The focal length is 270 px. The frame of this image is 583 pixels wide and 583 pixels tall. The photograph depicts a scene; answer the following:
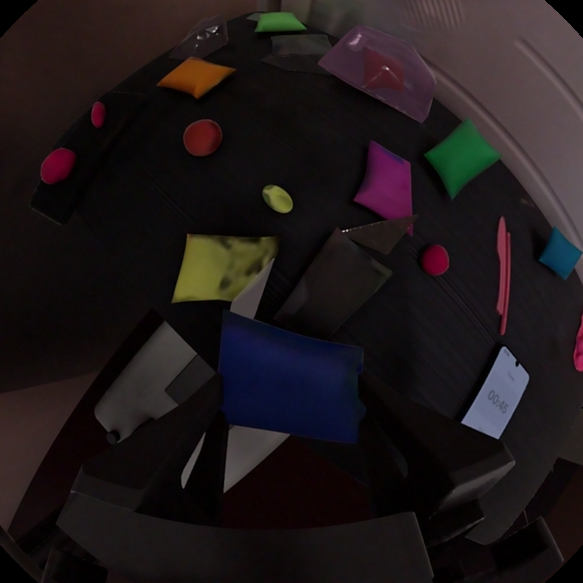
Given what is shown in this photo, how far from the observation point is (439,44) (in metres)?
0.169

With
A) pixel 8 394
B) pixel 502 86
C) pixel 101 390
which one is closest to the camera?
pixel 502 86

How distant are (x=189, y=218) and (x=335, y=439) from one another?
182 millimetres

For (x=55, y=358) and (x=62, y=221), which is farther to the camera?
(x=55, y=358)

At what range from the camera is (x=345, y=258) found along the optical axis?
17.2cm

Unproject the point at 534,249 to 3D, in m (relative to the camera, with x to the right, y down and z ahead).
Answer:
(0.284, -0.050, 0.217)

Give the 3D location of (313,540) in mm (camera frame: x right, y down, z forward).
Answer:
(4, 40, 30)

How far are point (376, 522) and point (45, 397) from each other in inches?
38.18

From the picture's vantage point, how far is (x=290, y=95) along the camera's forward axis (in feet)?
0.709

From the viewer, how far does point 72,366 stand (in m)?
0.592

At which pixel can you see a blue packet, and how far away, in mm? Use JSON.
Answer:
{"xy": [257, 397], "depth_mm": 96}

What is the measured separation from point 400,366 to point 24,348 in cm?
68.9

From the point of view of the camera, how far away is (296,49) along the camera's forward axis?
0.216 metres

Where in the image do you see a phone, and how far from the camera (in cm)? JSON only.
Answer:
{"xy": [487, 397], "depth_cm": 18.3}

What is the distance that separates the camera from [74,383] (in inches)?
26.16

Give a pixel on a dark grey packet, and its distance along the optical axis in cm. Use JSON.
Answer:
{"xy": [302, 57], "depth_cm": 21.9}

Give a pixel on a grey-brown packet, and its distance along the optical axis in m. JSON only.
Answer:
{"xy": [317, 305], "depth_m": 0.171}

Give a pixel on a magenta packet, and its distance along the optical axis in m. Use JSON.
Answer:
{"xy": [386, 194], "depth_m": 0.183}

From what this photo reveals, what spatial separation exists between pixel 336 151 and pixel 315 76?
113mm

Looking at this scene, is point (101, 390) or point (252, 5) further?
point (101, 390)

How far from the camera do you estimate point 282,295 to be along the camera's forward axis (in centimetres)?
19.1

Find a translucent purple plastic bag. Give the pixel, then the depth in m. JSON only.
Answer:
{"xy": [405, 69], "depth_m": 0.185}

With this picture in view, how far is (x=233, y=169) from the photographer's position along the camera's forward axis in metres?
0.201
